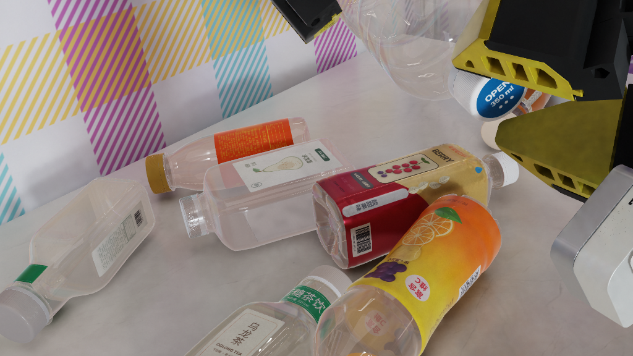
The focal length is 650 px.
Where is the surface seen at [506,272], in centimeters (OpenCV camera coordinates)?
(14.9, 7.4, 50.8)

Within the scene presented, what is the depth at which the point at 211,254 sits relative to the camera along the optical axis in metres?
0.566

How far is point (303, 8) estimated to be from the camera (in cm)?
33.7

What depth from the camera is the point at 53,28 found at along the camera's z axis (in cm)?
63.2

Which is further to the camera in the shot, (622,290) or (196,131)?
(196,131)

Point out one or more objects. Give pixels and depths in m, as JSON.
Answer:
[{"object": "clear tea bottle", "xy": [103, 239], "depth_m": 0.525}, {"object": "plastic bottle", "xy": [247, 201], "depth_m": 0.540}]

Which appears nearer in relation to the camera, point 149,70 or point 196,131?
point 149,70

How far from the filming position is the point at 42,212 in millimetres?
657

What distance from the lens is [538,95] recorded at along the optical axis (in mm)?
699

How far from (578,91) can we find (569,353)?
0.259 metres

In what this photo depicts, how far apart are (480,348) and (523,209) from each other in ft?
0.591

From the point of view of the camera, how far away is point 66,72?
65.3 cm

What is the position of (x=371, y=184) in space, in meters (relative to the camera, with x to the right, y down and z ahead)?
(0.044, 0.005, 0.515)

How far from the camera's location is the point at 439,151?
1.810ft

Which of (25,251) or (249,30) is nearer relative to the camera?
(25,251)

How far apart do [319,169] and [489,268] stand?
0.165 meters

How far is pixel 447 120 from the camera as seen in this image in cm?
75.1

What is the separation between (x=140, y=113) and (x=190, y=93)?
7.0 centimetres
